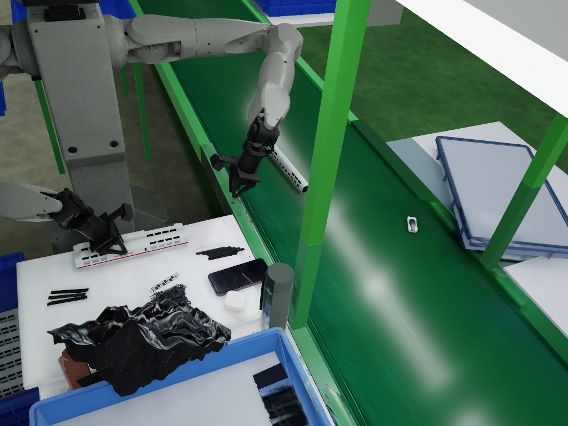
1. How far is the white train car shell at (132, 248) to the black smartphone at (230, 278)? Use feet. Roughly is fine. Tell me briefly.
Just about 1 ft.
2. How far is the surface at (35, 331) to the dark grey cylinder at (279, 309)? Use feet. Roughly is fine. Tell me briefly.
Just about 2 ft.
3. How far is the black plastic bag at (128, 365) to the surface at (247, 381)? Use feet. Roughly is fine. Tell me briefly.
Just about 1 ft.
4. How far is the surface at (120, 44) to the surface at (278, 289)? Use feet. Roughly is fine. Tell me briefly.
Just about 3 ft.
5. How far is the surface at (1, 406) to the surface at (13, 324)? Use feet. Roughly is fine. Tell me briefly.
Just about 1 ft.
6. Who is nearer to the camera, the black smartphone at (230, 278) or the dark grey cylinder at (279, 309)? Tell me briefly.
The dark grey cylinder, it seems.
